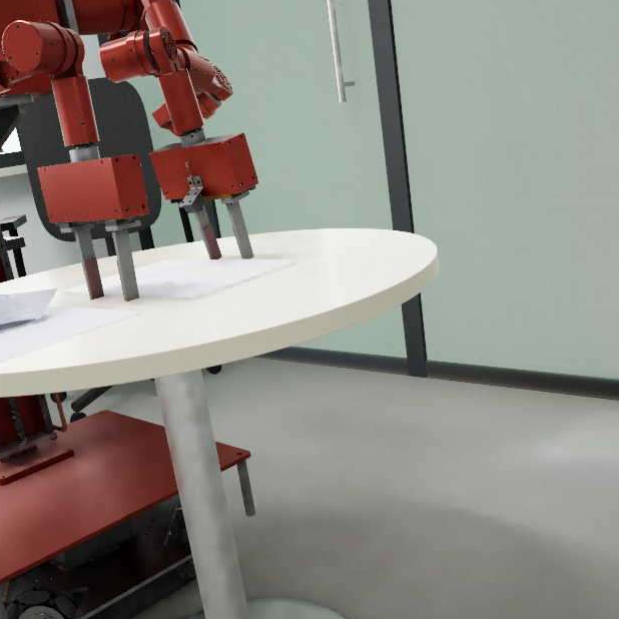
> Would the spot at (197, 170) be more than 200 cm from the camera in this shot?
No.
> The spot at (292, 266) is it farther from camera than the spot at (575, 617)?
No.
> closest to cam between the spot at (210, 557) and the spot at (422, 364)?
For the spot at (210, 557) versus the spot at (422, 364), closer to the camera is the spot at (210, 557).
